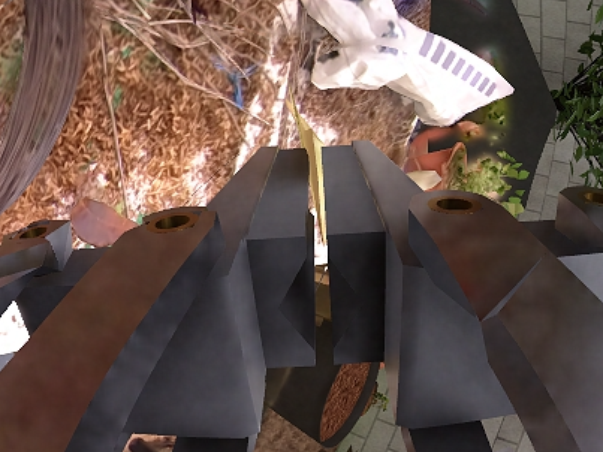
Work out how far the wire coil @ 12,154 is from the camera's viewpoint.
Answer:
24.7 centimetres
Depth reading at the white plastic bag @ 364,36?
Answer:
49.7 centimetres
How big is the depth gap between the spot at 355,72 and the spot at 21,169?
Answer:
24.1 centimetres
